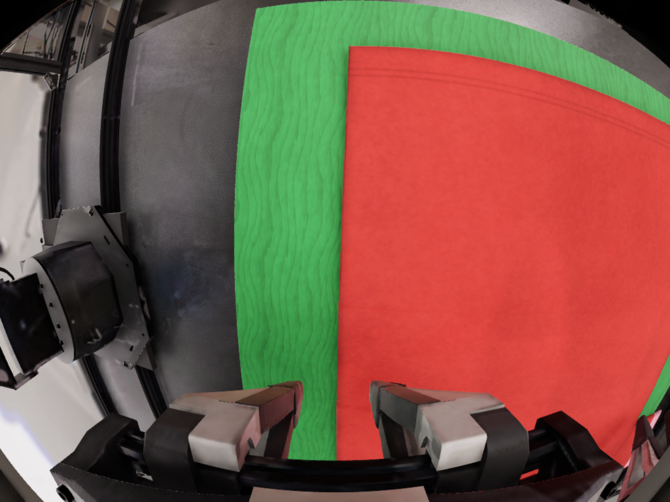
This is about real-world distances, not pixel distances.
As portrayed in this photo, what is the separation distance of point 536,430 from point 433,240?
100 millimetres

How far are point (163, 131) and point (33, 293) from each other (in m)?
0.215

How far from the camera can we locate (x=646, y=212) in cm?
10.8

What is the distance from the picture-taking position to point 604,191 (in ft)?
0.374

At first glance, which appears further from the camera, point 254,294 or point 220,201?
point 220,201

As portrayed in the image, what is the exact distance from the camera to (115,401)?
0.359 metres

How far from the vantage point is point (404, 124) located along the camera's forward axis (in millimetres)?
129

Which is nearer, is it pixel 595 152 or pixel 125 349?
pixel 595 152

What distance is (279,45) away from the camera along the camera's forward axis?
13.2 centimetres

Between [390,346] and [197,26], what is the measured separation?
32.6 centimetres

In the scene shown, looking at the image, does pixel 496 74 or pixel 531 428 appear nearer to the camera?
pixel 496 74

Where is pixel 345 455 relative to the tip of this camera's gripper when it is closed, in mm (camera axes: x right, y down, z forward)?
(7, 85, 40)

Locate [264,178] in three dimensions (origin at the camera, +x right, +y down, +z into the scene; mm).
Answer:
(-39, -40, 151)

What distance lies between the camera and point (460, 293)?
5.63 inches

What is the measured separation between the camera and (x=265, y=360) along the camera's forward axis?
179 mm

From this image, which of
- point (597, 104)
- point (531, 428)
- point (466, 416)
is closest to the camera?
point (466, 416)

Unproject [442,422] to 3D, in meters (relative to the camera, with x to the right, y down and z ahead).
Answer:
(0.028, 0.045, 0.062)

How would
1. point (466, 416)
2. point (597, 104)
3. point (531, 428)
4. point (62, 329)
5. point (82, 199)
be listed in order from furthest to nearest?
point (82, 199), point (62, 329), point (531, 428), point (597, 104), point (466, 416)

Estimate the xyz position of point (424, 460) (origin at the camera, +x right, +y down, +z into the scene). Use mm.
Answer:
(24, 56, 60)

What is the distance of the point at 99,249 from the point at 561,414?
381 millimetres

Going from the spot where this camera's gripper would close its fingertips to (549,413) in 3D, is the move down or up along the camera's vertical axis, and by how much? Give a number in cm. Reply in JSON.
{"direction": "down", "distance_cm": 4.9}

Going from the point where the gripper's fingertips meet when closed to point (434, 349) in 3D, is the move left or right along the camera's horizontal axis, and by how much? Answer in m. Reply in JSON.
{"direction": "right", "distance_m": 0.056}

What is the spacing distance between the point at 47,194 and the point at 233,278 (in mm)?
340

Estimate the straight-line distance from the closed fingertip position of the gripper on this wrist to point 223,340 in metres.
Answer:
0.170

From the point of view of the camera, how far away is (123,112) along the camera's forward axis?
233 millimetres

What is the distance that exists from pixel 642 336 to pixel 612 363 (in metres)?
0.035

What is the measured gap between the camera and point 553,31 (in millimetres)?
149
